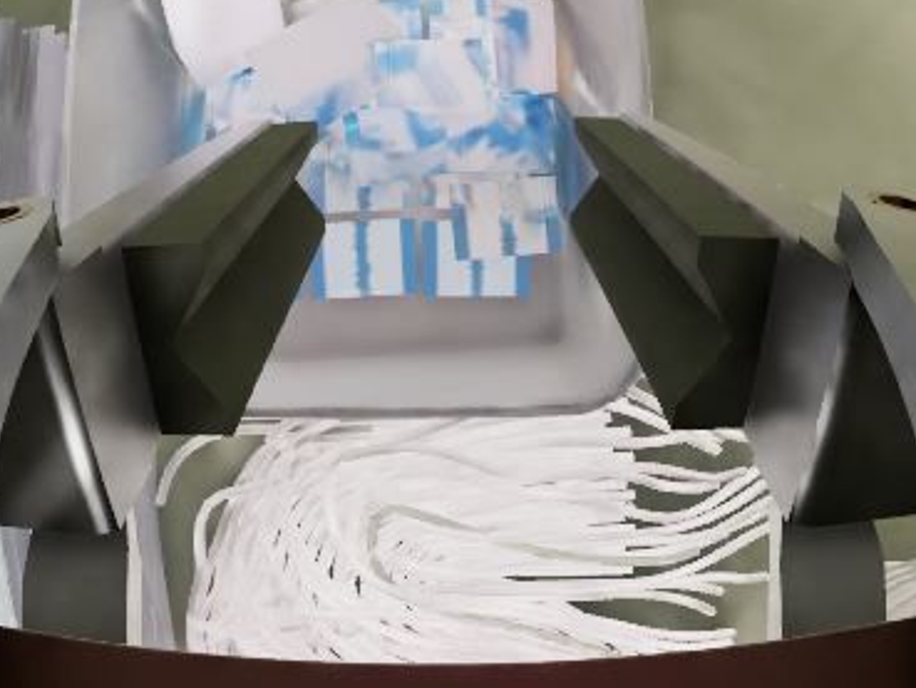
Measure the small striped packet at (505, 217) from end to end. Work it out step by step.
Real size ≈ 3.1 cm
Endpoints: (452, 223), (558, 213)
Size in the image = √((558 − 452)² + (223 − 213)²) = 106 px
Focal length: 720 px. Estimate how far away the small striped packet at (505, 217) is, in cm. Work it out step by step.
Distance from the camera = focal length × real size ÷ size in the image = 720 × 3.1 ÷ 106 = 21.1 cm
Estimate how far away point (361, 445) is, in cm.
20.4
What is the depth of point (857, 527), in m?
0.053
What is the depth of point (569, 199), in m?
0.200
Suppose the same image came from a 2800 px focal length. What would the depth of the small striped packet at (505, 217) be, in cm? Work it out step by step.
Distance from the camera = focal length × real size ÷ size in the image = 2800 × 3.1 ÷ 106 = 81.9 cm
